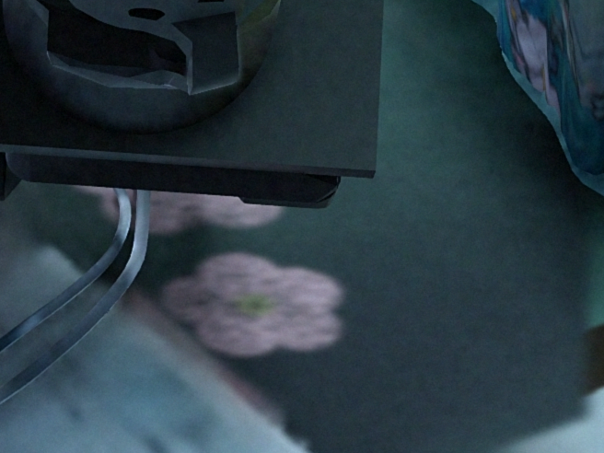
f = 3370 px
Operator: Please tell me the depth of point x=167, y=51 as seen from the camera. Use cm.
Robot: 62.4
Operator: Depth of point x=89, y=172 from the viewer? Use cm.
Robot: 71.6
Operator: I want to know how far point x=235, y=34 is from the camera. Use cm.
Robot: 60.0
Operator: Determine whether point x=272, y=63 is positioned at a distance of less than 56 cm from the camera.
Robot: Nope.
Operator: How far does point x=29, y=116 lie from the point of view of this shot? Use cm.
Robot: 69.6
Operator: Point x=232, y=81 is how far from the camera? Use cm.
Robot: 61.4
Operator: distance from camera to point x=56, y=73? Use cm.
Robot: 67.5
